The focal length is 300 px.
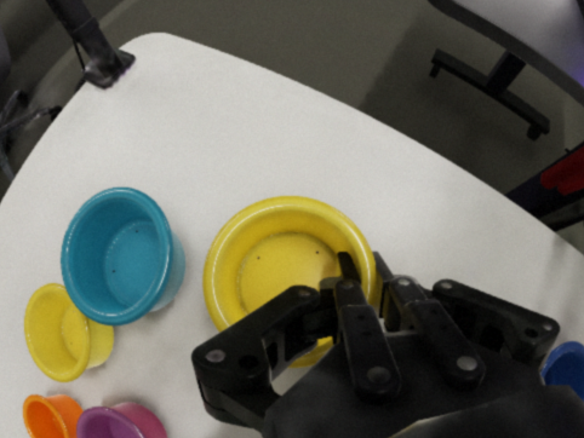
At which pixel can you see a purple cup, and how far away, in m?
[107, 433], 0.150 m

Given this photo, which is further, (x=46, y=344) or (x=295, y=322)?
(x=46, y=344)

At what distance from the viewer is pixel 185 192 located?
21.0 centimetres

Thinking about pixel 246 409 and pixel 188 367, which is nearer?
pixel 246 409

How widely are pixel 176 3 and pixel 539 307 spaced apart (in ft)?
5.511

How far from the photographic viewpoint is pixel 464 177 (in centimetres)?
21.2

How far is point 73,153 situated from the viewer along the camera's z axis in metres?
0.223

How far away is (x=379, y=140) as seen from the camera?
0.220m

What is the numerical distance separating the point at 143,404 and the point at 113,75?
0.931 feet

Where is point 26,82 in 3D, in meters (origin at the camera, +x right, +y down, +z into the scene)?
(-1.430, -0.691, 1.055)

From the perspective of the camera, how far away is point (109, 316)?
140 millimetres

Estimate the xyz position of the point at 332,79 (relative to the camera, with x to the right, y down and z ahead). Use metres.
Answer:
(0.140, -0.491, 0.980)

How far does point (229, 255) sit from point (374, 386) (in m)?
0.112

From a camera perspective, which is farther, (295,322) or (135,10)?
(135,10)

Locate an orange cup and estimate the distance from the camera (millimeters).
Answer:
[40,421], 140 millimeters

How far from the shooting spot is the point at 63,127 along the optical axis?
23.1 cm

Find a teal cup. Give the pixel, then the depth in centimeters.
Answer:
(92, 251), 17.6 centimeters

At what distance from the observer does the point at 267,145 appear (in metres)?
0.220

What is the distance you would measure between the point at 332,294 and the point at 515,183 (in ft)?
3.556

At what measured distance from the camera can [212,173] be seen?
0.702 feet

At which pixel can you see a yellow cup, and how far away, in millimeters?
[43,323], 157 millimeters
